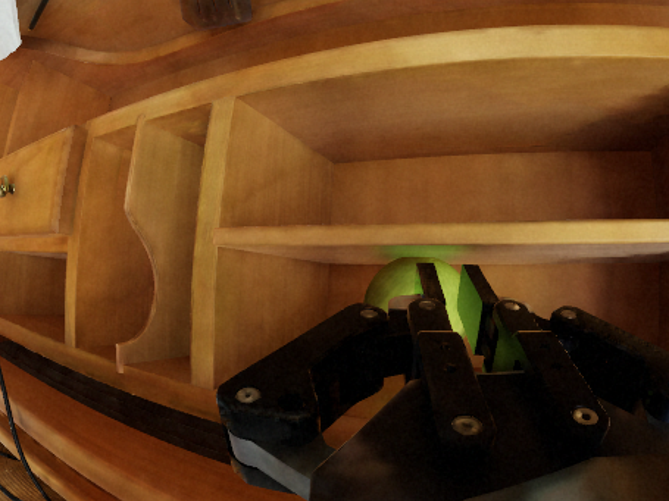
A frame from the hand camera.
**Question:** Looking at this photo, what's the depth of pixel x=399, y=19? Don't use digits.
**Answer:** three hundred twenty-nine millimetres

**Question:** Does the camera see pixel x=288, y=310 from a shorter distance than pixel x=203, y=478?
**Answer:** no

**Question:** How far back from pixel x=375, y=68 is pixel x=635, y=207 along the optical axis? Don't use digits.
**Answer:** fifty-five millimetres

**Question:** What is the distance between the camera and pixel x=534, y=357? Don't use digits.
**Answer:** eighty-eight millimetres

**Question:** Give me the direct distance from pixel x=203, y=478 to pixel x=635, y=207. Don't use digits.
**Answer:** three hundred thirteen millimetres

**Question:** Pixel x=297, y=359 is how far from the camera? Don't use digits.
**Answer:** ninety-eight millimetres

